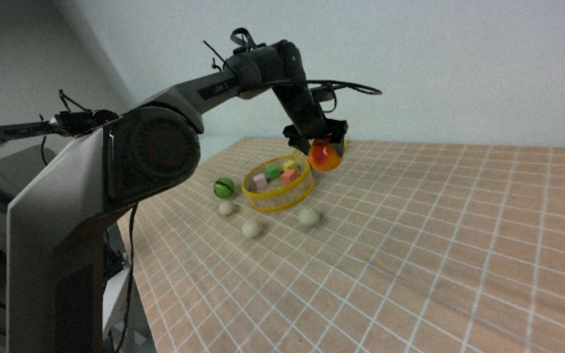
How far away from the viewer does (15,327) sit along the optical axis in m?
0.127

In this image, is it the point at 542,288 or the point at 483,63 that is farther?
the point at 483,63

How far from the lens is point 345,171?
2.175 feet

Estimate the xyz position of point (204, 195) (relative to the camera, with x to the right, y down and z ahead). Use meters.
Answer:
(-0.310, 0.073, 0.851)

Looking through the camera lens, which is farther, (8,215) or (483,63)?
(483,63)

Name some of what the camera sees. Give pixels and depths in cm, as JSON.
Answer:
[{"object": "bun", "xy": [308, 213], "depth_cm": 50.1}, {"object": "green watermelon", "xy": [225, 190], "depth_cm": 72.1}]

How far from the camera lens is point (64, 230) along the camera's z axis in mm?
137

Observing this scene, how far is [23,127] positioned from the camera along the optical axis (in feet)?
1.589

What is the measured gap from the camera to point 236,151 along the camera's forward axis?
119.7 centimetres

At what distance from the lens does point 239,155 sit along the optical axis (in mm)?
1113

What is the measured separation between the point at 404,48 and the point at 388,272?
555 mm

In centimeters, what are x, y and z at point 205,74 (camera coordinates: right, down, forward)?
(-47.6, -63.3, 131.8)

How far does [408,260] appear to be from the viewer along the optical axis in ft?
1.213

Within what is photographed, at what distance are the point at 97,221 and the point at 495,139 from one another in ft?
2.564

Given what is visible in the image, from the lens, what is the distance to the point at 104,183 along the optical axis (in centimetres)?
13.7

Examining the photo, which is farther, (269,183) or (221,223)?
(269,183)

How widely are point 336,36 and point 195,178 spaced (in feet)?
2.748

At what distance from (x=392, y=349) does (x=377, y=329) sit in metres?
0.027
